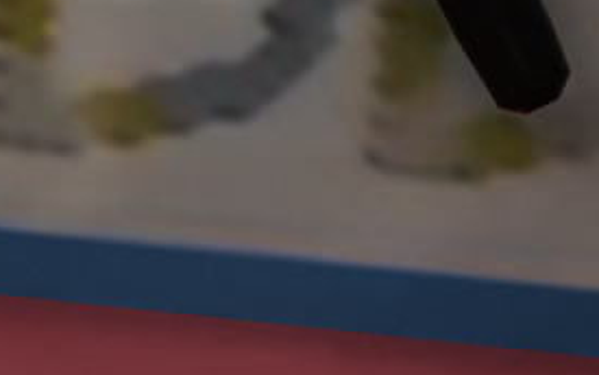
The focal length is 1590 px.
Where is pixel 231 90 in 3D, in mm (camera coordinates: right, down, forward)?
(-8, -11, 181)

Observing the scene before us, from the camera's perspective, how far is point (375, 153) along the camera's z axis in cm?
18.1

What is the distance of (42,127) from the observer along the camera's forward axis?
18.0cm

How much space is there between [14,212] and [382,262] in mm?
42

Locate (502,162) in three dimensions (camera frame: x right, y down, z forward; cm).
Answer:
(2.3, -0.3, 18.1)

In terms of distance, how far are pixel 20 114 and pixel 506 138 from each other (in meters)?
0.06

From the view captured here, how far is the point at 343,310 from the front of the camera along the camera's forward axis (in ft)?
0.58

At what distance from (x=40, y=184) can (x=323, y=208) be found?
0.105 ft

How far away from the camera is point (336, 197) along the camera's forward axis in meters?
0.18

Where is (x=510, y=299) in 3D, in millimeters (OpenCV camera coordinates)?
(23, 13, 179)

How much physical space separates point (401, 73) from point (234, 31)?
0.02 metres

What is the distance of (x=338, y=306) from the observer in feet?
0.59

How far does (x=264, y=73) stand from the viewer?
0.18 meters

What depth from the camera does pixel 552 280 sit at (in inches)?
7.07

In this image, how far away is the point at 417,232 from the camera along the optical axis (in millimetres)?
180

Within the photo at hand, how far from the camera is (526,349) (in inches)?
7.02
